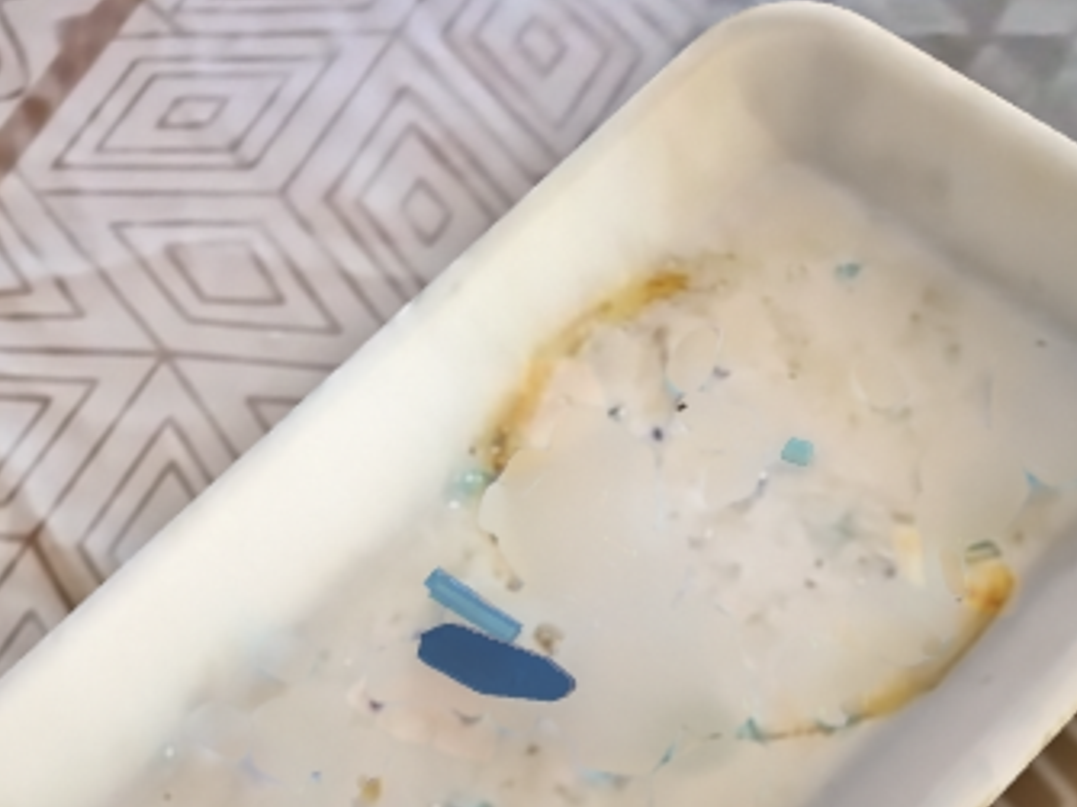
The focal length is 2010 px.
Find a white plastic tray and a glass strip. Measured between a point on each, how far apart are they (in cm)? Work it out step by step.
White plastic tray: at (769, 467), depth ≈ 40.1 cm
Glass strip: at (454, 641), depth ≈ 39.1 cm
Difference in the image plane ≈ 7.2 cm
Depth difference = 40.1 - 39.1 = 1.0 cm
Distance = sqrt(difference in the image plane^2 + depth difference^2) = sqrt(7.2^2 + 1.0^2) = 7.3 cm
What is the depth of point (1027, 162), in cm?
40.1
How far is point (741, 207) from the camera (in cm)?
43.3
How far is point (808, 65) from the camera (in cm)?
43.0
